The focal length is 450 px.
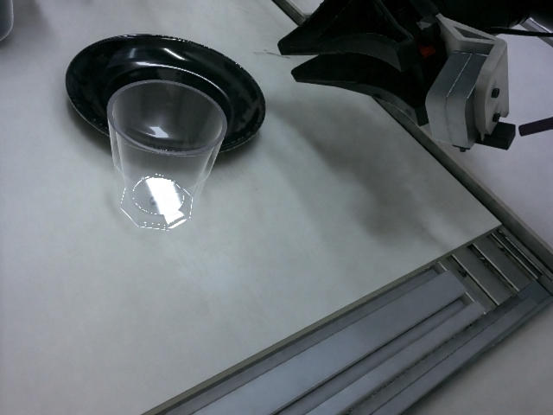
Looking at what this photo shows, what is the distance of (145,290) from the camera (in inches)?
10.12

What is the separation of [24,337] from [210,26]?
36.5 cm

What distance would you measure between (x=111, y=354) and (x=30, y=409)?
0.134ft

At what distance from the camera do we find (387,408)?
0.972 feet

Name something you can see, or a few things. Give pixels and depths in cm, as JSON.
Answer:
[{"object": "clear cup", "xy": [151, 132], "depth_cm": 28.6}]

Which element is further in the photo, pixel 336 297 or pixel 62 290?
pixel 336 297

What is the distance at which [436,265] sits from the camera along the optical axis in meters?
0.358

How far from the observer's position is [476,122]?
260 millimetres

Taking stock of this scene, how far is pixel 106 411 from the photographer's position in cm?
21.1

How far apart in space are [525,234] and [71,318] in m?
0.358

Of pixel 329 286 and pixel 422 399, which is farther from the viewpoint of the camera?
pixel 422 399

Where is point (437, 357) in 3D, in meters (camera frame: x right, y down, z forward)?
(0.123, 0.114, 0.344)

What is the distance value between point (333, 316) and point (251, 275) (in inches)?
2.30

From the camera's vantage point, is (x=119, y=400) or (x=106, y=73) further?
(x=106, y=73)

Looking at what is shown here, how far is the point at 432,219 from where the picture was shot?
0.370m

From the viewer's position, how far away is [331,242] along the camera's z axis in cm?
32.1

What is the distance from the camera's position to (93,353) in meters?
0.227

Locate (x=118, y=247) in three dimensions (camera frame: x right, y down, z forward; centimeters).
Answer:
(-9.5, 2.4, 27.1)
